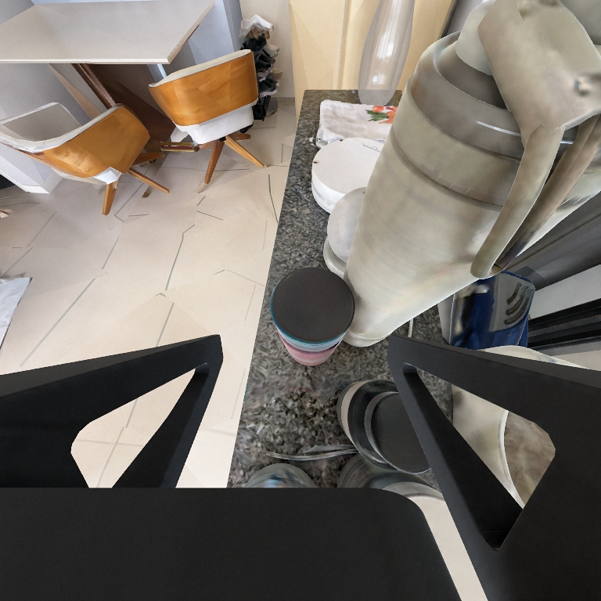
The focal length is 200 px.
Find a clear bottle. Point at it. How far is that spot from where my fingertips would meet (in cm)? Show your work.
Where the fingertips would meet: at (305, 347), depth ~ 9.7 cm
Clear bottle: at (386, 32), depth ~ 39.1 cm
Ahead = object depth - fingertip depth = 39.1 - 9.7 = 29.4 cm
Right of the fingertips ~ 16.4 cm
Down from the fingertips ~ -54.2 cm
Total distance = sqrt(ahead**2 + right**2 + down**2) = sqrt(29.4**2 + 16.4**2 + (-54.2)**2) = 63.8 cm
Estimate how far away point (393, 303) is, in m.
0.13
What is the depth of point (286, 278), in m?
0.16
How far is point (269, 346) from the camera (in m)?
0.28
